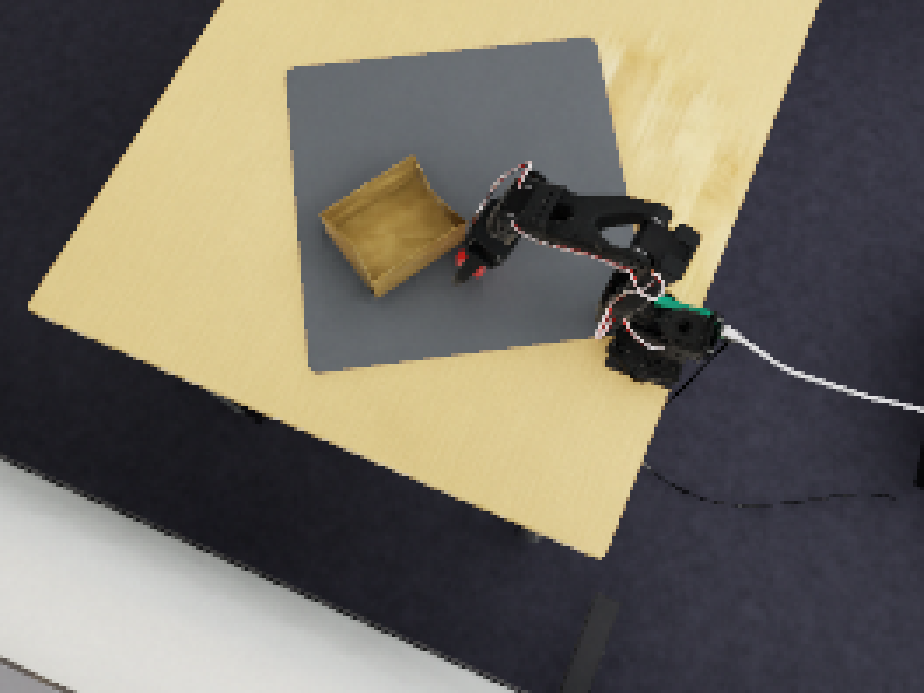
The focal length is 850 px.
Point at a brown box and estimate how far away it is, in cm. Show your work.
Position in the image: (372, 232)
Opposite edges: (367, 182), (423, 265)
Apparent size = √((423 - 367)² + (265 - 182)²) = 100 px
Real size ≈ 11.6 cm
Distance = focal length · real size / apparent size = 850 · 11.6 / 100 = 98.6 cm
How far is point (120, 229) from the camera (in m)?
0.993
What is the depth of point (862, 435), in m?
1.712
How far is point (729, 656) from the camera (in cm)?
158.1
